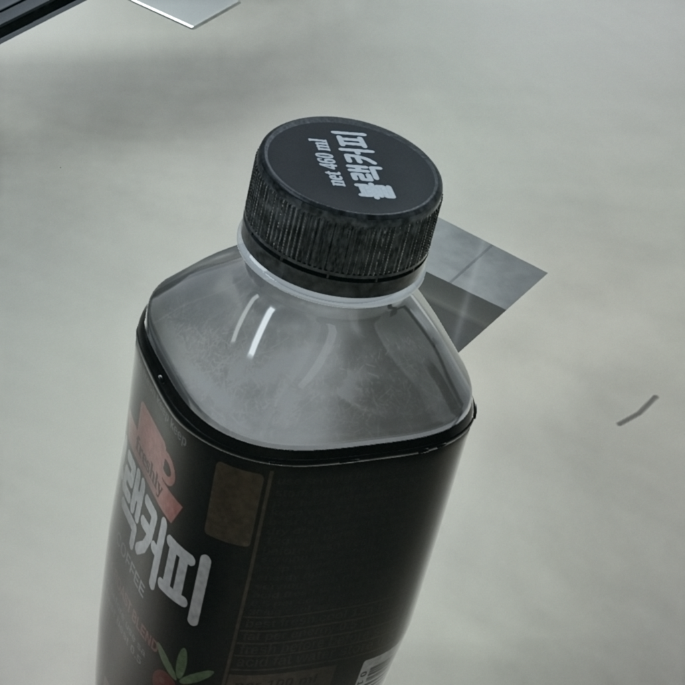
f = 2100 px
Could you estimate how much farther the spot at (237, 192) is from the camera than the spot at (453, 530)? Approximately 12.6 cm.
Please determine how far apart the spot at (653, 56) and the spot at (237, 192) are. Straight line: 23.8 cm.
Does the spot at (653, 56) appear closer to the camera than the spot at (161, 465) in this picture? No
